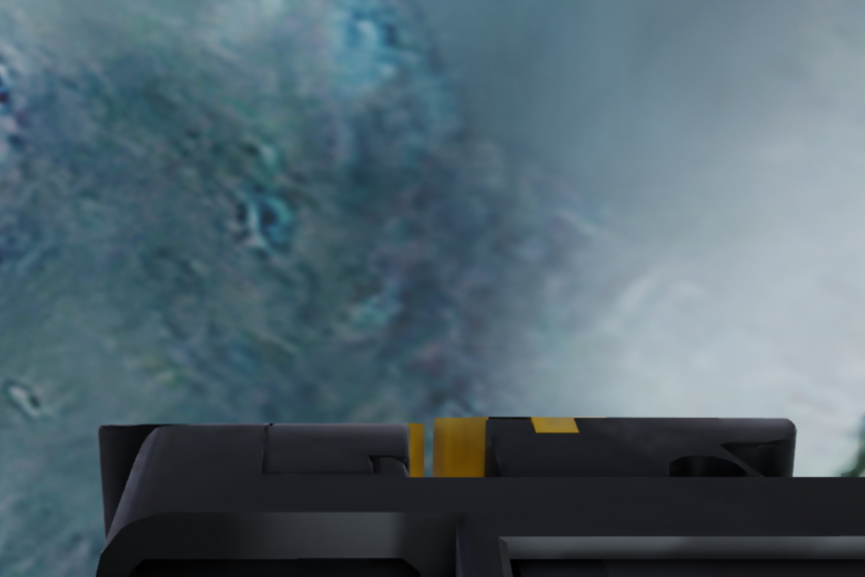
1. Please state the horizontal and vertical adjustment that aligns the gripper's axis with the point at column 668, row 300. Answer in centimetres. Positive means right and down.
[3.8, -1.6]
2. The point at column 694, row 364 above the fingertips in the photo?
Yes
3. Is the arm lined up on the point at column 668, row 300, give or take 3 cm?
No
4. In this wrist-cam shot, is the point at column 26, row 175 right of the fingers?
No
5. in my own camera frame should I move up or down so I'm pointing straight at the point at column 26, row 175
up
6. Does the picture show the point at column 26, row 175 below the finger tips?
No
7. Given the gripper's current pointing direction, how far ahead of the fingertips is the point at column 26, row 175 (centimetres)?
3.8
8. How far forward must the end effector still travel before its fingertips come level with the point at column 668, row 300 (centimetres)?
3.0
